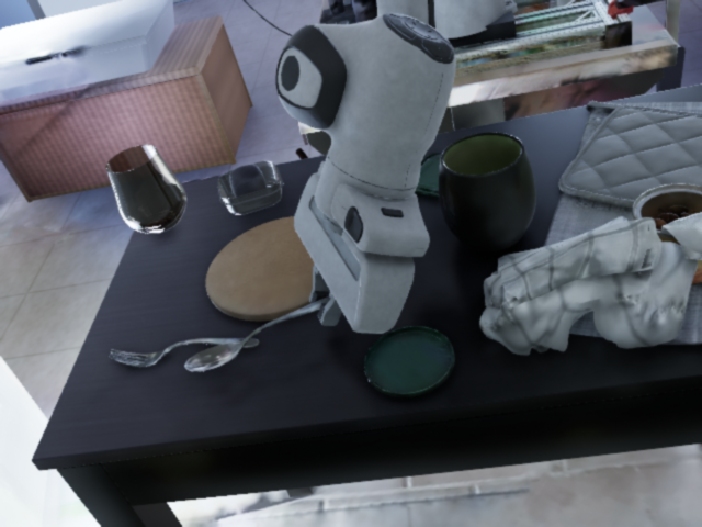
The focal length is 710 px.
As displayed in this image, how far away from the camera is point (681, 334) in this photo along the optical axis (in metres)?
0.636

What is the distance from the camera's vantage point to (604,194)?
810 millimetres

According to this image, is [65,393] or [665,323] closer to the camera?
[665,323]

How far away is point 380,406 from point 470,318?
0.443 feet

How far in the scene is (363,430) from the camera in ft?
2.190

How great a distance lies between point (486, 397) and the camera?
2.088 ft

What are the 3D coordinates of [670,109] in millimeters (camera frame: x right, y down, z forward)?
(418, -201, 932)

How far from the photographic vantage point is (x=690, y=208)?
28.21 inches

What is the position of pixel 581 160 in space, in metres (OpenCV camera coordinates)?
(0.283, -0.126, 0.875)

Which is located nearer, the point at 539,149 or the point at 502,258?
the point at 502,258

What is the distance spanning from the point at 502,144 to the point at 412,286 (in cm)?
18.4

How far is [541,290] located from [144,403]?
410mm

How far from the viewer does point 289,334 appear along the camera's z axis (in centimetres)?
76.2

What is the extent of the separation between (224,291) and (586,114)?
0.542m

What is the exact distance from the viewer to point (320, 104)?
0.629m

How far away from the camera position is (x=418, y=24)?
61.1cm

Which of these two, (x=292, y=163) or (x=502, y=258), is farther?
(x=292, y=163)
